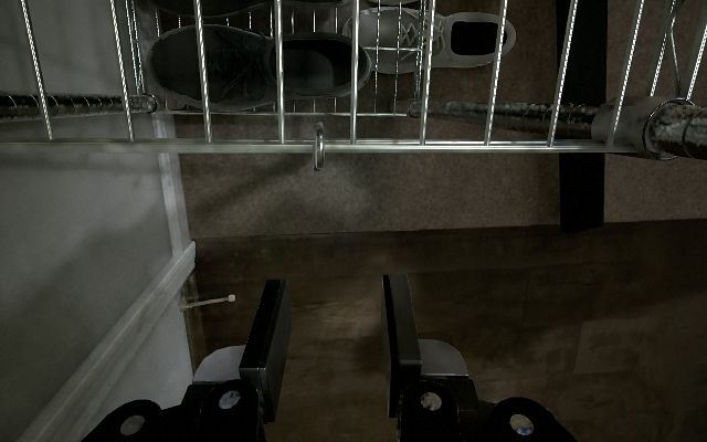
Operator: Please compare the spot at (569,208) and the wire shelf rack located at (677,135) and say which is nearer to the camera.
Robot: wire shelf rack located at (677,135)
Operator: What's the z-distance of the spot at (669,239) from the camera? [mm] Just the number.
Robot: 898
Operator: Would the spot at (495,439) be more than 40 millimetres from the camera in this shot? Answer yes or no.
Robot: Yes.
Operator: Find the distance between the metal hook located at (320,157) and the camera. [mm] Just the number.
Robot: 162
Operator: Estimate how far the metal hook located at (320,157) lies from the wire shelf rack located at (677,135) in the physical scene. [mm] Just the number.
Robot: 149
Operator: depth check: the spot at (574,362) vs the spot at (679,20), which is farther
Robot: spot at (574,362)
Operator: What's the distance from my viewpoint to the spot at (326,364)? [mm] Just the number.
Robot: 890
